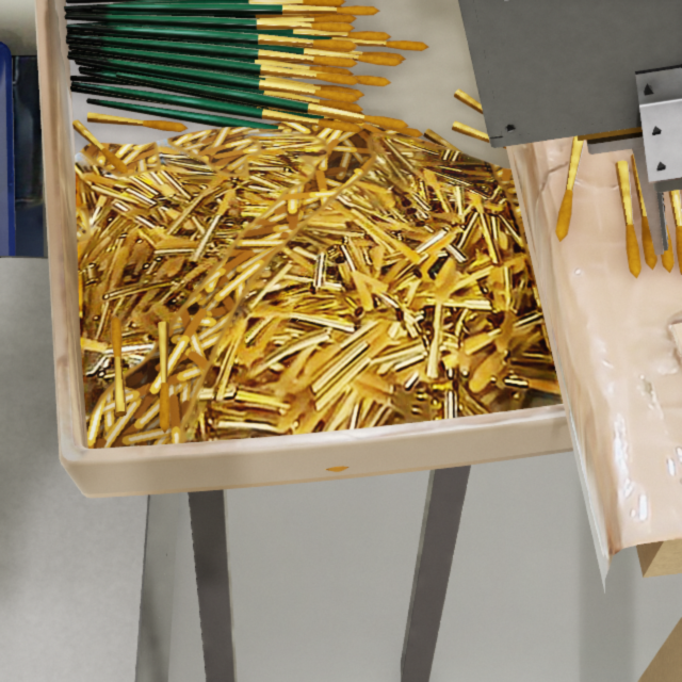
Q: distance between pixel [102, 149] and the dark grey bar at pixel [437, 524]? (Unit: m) ~0.379 metres
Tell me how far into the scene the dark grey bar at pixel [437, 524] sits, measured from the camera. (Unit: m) ~1.174 metres
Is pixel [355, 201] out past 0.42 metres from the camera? yes
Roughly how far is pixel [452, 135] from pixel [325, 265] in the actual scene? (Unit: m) ~0.167 metres
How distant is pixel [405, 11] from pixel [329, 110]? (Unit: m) ~0.122 metres
